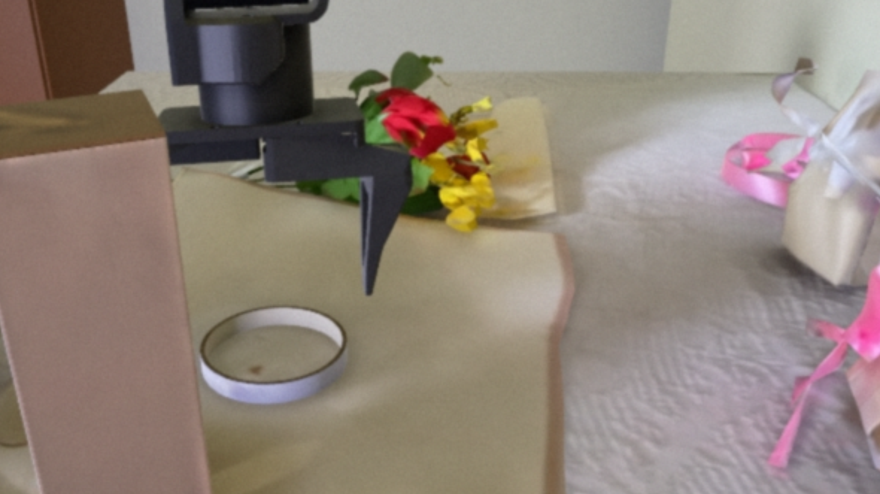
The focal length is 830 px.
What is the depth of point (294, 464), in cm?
37.9
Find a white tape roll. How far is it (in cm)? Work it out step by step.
Position in the image: (245, 320)
Endpoints: (199, 354), (347, 354)
Span in the image = 347 - 199 = 148 px
Physical span ≈ 7.9 cm
Distance from the camera = focal length * physical span / span in the image = 830 * 7.9 / 148 = 44.3 cm
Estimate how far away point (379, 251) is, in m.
0.425
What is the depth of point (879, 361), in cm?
36.6
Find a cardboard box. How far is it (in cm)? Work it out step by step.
Position in the image: (132, 370)
Endpoints: (4, 343), (187, 299)
Span in the image = sqrt((187 - 4)^2 + (343 - 299)^2) = 188 px
Physical span ≈ 6.3 cm
Distance from the camera = focal length * physical span / span in the image = 830 * 6.3 / 188 = 27.8 cm
